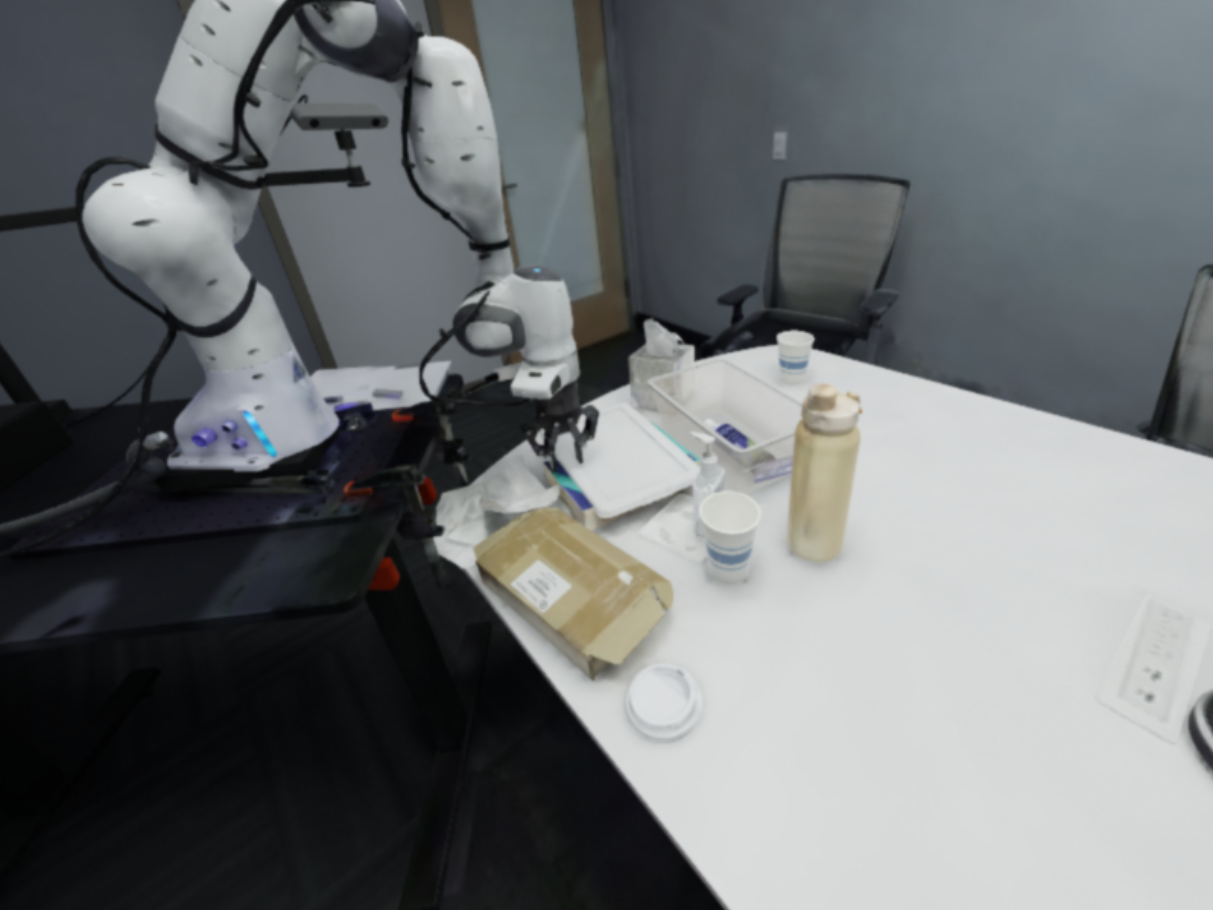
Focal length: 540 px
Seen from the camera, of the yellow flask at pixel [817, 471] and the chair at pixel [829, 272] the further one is the chair.
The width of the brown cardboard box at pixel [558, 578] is 158 mm.
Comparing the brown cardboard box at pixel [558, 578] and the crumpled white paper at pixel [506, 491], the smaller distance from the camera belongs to the brown cardboard box.
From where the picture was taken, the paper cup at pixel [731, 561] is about 757 mm away.
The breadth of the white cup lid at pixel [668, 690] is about 92 mm.
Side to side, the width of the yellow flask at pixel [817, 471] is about 83 mm.
